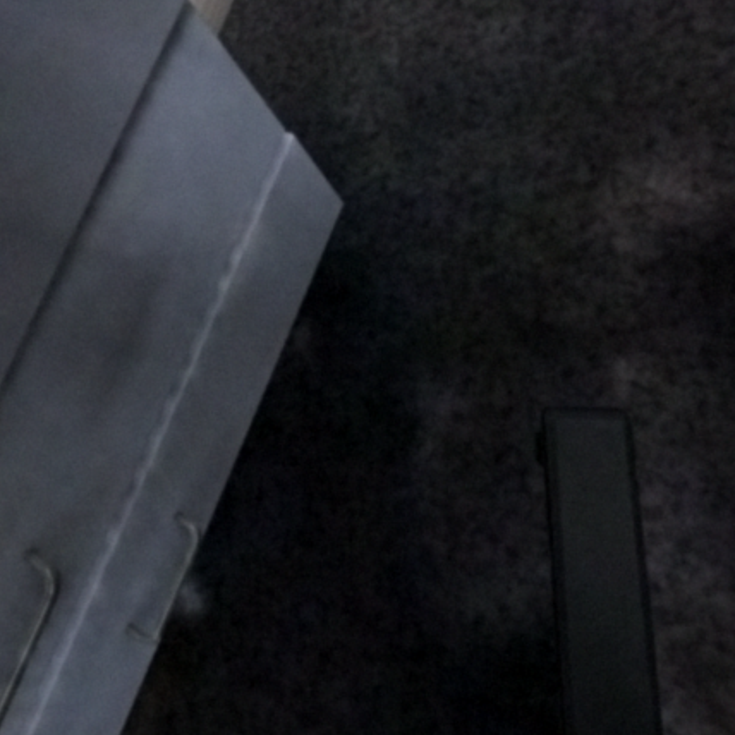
Q1. If you stretched a string from the surface at x=715, y=174 straight to the drawer near x=170, y=510, how long would it be (inches)? Roughly is fine.
A1. 25

Q2. Estimate depth: the drawer near x=170, y=510. (in inches) Roughly is fine.
A2. 17

Q3. How far into the scene is the surface at x=663, y=608, counting from the camera (inches)? Roughly is fine.
A3. 20

Q4. Estimate the distance from the camera to the surface at x=280, y=667. (in inches) Roughly is fine.
A4. 23

